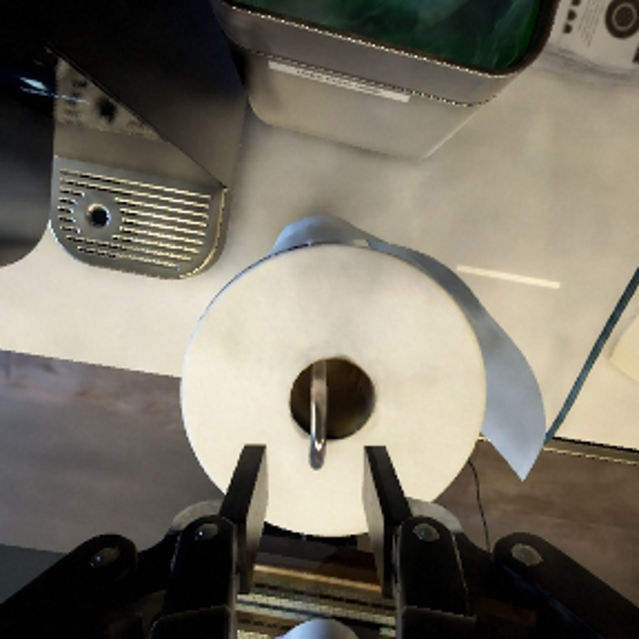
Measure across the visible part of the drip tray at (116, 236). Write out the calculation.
True span ≈ 11.7 cm
Edge pixels: (126, 272), (144, 173)
Apparent span = √((144 - 126)² + (272 - 173)²) = 101 px
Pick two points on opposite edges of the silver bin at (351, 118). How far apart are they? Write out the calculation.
True span ≈ 21.1 cm
Edge pixels: (239, 79), (454, 131)
Apparent span = √((454 - 239)² + (131 - 79)²) = 221 px
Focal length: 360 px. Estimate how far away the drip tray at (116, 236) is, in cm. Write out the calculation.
Depth = focal length × true span / apparent span = 360 × 11.7 / 101 = 41.7 cm
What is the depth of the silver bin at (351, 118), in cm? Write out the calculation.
Depth = focal length × true span / apparent span = 360 × 21.1 / 221 = 34.4 cm
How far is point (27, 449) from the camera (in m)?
1.449
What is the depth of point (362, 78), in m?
0.290
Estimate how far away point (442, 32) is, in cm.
36.4
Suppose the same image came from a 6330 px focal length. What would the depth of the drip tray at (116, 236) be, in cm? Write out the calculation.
Depth = focal length × true span / apparent span = 6330 × 11.7 / 101 = 733.3 cm
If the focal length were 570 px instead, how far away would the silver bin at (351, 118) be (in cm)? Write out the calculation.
Depth = focal length × true span / apparent span = 570 × 21.1 / 221 = 54.4 cm
